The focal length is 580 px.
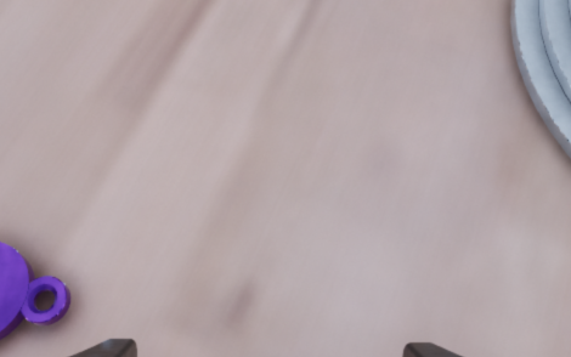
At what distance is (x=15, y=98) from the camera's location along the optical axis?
0.25m

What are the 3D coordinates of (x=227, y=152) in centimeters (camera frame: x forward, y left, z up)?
(23.7, 2.4, 1.1)

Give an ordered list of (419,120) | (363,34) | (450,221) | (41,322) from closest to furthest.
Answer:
(41,322)
(450,221)
(419,120)
(363,34)

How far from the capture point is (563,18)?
0.25 metres

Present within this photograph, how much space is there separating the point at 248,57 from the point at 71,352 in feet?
0.47

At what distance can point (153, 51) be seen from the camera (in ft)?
0.86

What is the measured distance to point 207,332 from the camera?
0.20m

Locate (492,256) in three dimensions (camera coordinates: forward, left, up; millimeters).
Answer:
(215, -76, -29)

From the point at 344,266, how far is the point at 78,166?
11.6cm

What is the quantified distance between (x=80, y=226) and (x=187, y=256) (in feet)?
0.15

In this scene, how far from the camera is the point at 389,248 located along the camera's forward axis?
8.55 inches

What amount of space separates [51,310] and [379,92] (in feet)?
0.51

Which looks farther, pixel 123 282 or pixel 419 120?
pixel 419 120

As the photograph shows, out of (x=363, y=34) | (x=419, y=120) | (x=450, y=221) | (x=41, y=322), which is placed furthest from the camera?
(x=363, y=34)

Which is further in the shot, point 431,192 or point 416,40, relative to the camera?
point 416,40

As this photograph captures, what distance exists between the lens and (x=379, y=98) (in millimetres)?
247

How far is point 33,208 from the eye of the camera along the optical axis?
0.23 m

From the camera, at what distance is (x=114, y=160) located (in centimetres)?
23.6

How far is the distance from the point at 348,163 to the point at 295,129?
0.03 metres

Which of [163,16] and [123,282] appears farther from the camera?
[163,16]

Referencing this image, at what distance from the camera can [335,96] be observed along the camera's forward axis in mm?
248

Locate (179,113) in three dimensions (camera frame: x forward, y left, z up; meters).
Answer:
(0.246, 0.046, 0.028)

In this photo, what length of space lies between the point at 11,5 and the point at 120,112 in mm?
88
